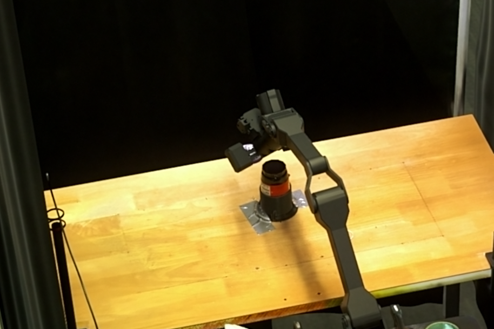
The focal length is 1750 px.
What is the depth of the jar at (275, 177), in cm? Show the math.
True span ≈ 9.1 cm
Opposite edges: (275, 159), (275, 195)
Span in the image = 195 - 159 = 36 px
Depth = focal length × true span / span in the image = 1750 × 9.1 / 36 = 442.4 cm
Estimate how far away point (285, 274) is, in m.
4.18
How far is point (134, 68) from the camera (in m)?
4.60
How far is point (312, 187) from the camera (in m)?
4.42
